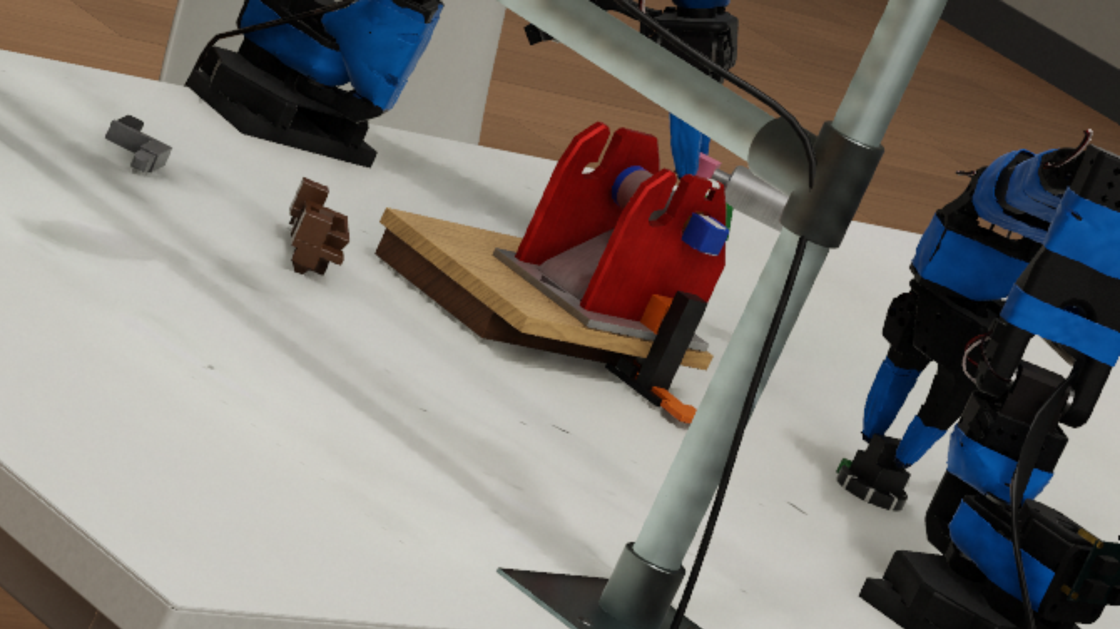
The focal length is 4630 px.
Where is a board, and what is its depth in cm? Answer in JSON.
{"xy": [450, 280], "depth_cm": 262.0}
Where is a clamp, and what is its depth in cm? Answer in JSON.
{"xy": [669, 358], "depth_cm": 262.8}
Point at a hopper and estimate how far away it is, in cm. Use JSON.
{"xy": [331, 236], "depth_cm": 256.8}
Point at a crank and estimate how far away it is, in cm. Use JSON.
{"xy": [154, 153], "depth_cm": 263.0}
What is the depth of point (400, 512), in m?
2.224
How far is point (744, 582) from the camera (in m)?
2.366
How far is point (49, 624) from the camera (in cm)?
209.4
